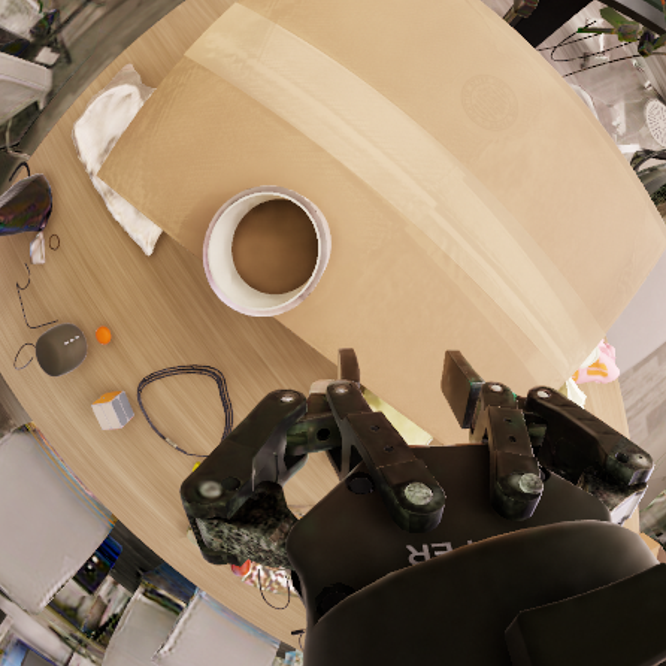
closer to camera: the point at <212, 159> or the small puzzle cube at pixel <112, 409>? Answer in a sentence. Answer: The point at <212, 159> is closer to the camera.
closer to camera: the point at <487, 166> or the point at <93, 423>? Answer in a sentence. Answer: The point at <487, 166> is closer to the camera.
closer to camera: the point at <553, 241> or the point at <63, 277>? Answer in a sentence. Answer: The point at <553, 241> is closer to the camera.
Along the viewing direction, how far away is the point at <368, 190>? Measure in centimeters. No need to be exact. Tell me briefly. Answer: Looks like 27 centimeters.
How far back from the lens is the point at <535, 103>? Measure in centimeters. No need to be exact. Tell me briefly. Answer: Approximately 23 centimeters.
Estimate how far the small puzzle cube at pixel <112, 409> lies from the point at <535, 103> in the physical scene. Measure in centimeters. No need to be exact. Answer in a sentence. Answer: They're about 75 centimeters apart.
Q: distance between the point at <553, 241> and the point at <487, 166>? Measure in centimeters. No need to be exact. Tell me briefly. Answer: Looks like 9 centimeters.
